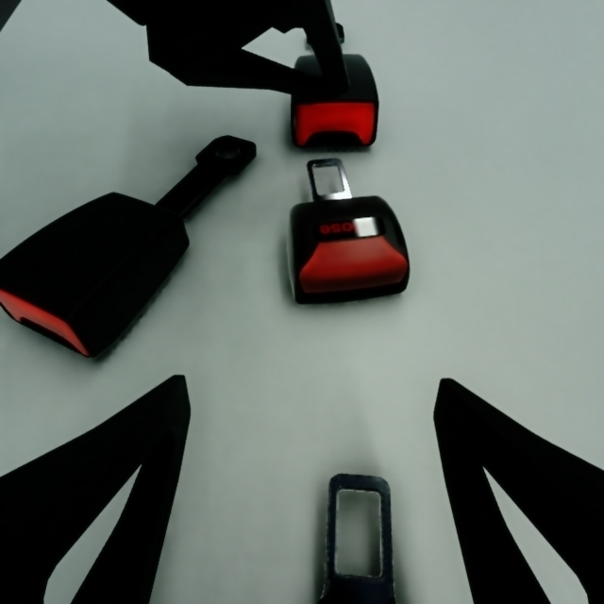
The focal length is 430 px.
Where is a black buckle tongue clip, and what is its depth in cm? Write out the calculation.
Pixel: (335, 243)
Endpoints: (286, 235), (400, 223)
Size in the image = √((400 - 286)² + (235 - 223)²) = 115 px
Physical size ≈ 4.9 cm
Depth = focal length × physical size / size in the image = 430 × 4.9 / 115 = 18.3 cm
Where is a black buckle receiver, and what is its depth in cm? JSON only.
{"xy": [92, 258], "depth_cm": 17.3}
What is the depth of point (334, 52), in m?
0.177
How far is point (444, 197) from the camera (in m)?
0.236
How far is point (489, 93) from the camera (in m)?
0.292
